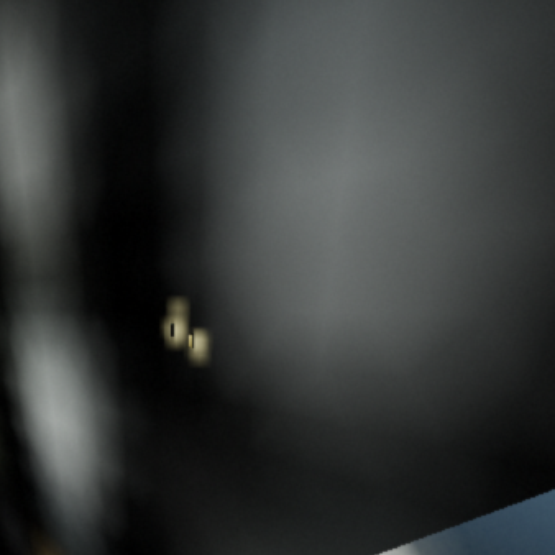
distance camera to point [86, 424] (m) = 0.318
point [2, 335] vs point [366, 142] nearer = point [366, 142]
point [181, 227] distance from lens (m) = 0.213
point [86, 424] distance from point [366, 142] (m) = 0.246
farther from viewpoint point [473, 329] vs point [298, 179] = point [298, 179]
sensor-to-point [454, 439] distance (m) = 0.157
